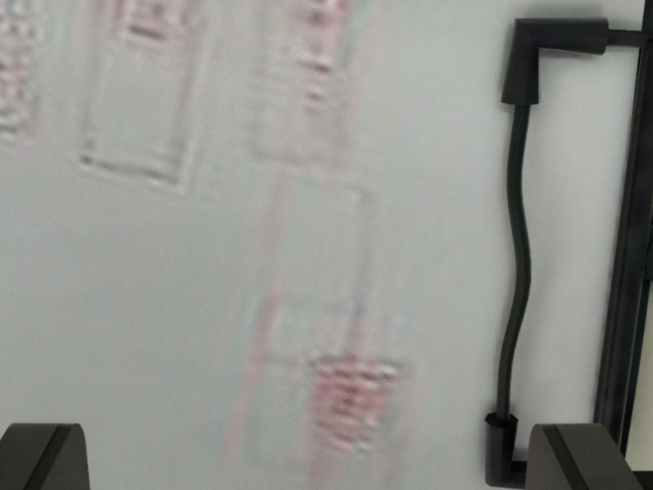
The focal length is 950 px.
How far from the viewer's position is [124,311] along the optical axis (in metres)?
0.191

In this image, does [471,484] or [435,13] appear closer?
[435,13]

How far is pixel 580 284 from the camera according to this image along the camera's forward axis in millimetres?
189

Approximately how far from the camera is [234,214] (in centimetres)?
18.4

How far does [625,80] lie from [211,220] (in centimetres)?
8.2

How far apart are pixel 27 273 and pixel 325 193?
0.061m

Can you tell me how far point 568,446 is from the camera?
9.5cm

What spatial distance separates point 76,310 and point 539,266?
0.093m

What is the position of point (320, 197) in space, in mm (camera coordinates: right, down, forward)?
(-1, -9, 183)

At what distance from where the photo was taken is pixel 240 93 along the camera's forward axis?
0.177 m

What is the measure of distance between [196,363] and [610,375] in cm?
8.3

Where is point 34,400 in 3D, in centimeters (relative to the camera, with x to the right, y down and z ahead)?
(-6.1, 3.2, 19.7)

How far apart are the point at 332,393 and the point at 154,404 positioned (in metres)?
0.037

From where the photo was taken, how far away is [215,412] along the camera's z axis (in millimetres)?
198

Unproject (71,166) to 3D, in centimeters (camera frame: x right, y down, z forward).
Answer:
(-4.9, -1.5, 18.1)

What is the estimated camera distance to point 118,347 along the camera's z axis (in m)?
0.193

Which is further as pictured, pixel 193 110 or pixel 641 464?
pixel 641 464

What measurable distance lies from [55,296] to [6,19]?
0.054 meters

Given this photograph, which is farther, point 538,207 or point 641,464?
point 641,464

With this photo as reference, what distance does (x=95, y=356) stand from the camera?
194 millimetres

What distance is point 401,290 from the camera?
0.622ft
